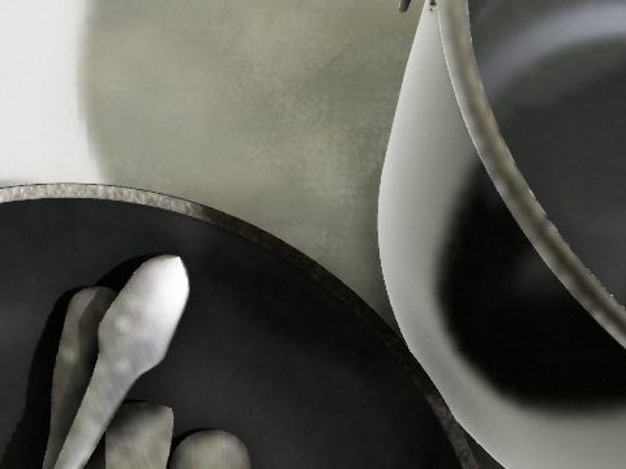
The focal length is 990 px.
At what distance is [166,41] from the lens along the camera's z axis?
0.311m

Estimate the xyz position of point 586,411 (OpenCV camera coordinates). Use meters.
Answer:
(0.053, 0.034, 0.192)

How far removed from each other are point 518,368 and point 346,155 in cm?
11.7

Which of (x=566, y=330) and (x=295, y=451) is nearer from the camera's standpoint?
(x=566, y=330)

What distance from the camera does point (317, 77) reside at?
0.312 metres

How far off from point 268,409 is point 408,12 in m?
0.141

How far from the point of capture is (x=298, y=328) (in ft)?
0.854

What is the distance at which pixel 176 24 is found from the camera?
31.4 centimetres

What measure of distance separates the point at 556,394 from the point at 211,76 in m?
0.159

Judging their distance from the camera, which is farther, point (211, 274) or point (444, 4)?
point (211, 274)

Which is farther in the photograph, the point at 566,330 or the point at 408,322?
the point at 408,322

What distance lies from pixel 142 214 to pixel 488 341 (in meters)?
0.097

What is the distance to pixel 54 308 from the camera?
0.874ft

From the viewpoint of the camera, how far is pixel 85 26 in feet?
1.018

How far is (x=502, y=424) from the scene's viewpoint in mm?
231

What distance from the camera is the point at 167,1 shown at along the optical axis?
317mm

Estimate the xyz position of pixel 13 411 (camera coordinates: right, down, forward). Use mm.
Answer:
(-79, 47, 259)
